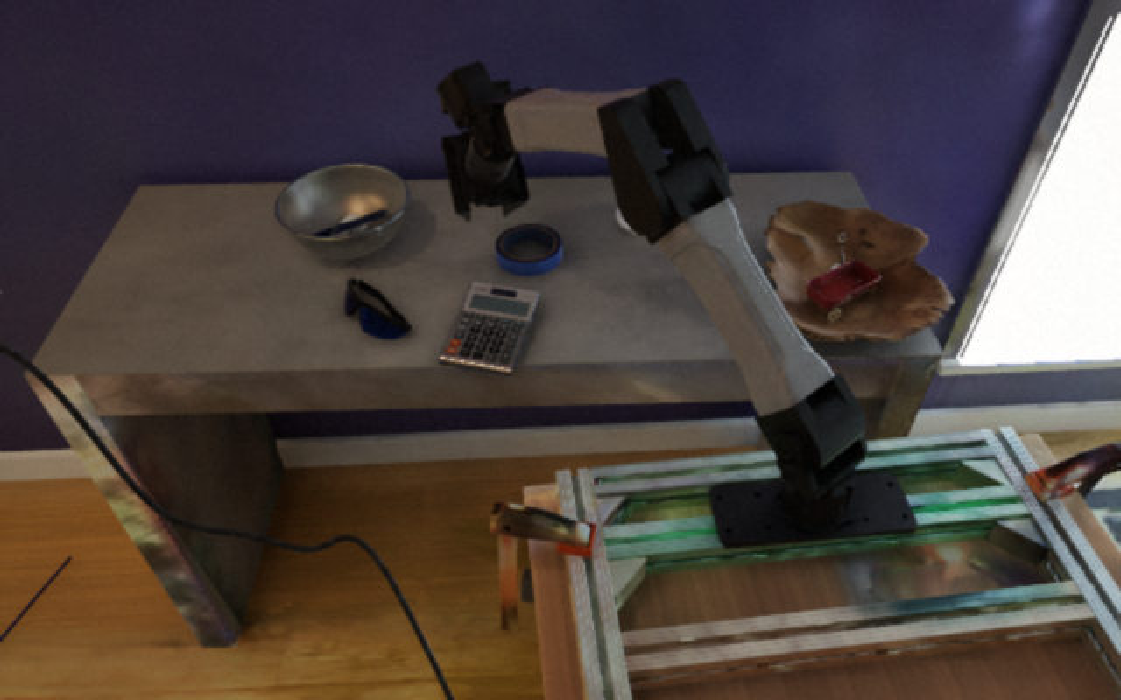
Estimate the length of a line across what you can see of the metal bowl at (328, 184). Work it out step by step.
Physical size ~ 19.1 cm
Edge pixels: (275, 210), (404, 210)
Apparent size = 404 - 275 = 129 px
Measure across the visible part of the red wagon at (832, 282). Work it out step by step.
Physical size ~ 9.1 cm
Edge pixels: (809, 302), (859, 260)
Apparent size = sqrt((859 - 809)**2 + (302 - 260)**2) = 65 px
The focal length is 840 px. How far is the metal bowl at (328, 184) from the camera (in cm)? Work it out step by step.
Distance from the camera = focal length * physical size / apparent size = 840 * 19.1 / 129 = 124.4 cm
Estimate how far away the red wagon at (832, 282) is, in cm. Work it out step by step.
Distance from the camera = focal length * physical size / apparent size = 840 * 9.1 / 65 = 117.6 cm
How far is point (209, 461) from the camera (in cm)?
151.1
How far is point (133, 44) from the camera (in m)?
1.248
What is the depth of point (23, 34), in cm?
122.9
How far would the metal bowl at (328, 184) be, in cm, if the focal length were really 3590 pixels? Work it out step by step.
Distance from the camera = focal length * physical size / apparent size = 3590 * 19.1 / 129 = 531.5 cm
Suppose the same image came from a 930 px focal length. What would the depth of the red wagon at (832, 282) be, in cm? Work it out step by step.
Distance from the camera = focal length * physical size / apparent size = 930 * 9.1 / 65 = 130.2 cm
